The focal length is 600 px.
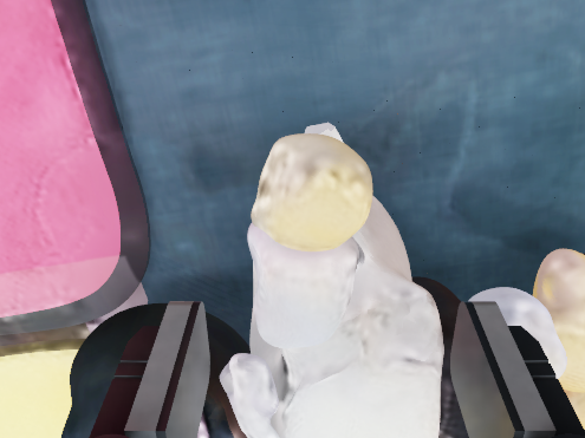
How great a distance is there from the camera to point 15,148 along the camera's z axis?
0.19 m

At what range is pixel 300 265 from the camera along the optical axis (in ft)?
0.49

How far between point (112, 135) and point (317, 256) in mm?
78

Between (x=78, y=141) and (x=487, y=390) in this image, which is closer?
(x=487, y=390)

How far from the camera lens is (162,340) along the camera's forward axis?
0.375 ft

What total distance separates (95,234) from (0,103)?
0.05 m

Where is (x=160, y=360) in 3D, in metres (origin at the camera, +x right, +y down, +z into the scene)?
(-0.024, 0.026, 0.109)

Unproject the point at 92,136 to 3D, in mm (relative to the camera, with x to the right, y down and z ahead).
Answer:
(-61, -25, 186)

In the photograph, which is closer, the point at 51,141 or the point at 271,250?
the point at 271,250

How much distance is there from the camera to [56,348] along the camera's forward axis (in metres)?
0.23

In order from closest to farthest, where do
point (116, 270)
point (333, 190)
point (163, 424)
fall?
point (163, 424) < point (333, 190) < point (116, 270)

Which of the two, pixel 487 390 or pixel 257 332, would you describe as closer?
pixel 487 390

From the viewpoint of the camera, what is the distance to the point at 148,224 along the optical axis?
0.661ft

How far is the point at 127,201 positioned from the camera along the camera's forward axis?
0.20m

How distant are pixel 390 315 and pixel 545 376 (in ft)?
0.19

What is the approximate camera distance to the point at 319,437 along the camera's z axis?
170mm

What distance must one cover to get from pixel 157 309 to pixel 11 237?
6.0 centimetres

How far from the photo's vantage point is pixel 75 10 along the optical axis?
0.552 feet

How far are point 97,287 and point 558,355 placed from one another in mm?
151

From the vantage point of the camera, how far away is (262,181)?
155 mm

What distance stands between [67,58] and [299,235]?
0.09 m

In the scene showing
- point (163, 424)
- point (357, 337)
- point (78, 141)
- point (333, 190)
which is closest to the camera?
point (163, 424)

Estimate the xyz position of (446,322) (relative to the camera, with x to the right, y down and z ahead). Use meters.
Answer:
(0.043, 0.029, 0.167)
